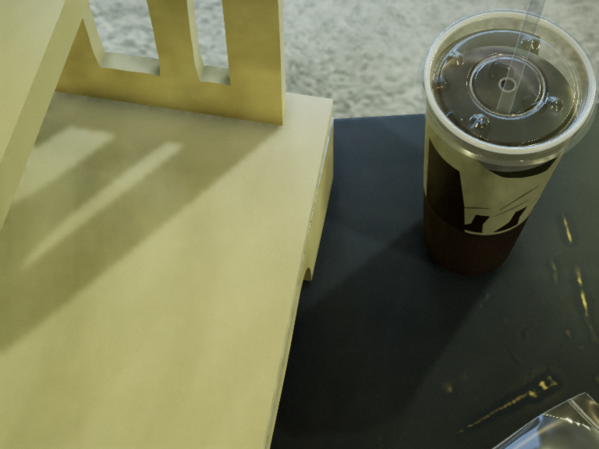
The actual distance between the drinking straw at pixel (522,49) and pixel (437,8) is close to 780 millimetres.
Pixel (223,390) lies at a distance from pixel (213,163) of about 137 millimetres.
From where the picture was taken, pixel (213,163) is about 561 millimetres away.
The distance from the camera to the drinking straw at pixel (522,49) is 487 millimetres.
The camera depth at pixel (223,390) is 493 millimetres.
Seen from the camera, pixel (437,8) lies at a depth of 1242 millimetres.
As for pixel (140,411) and pixel (359,122), the farther away is pixel (359,122).
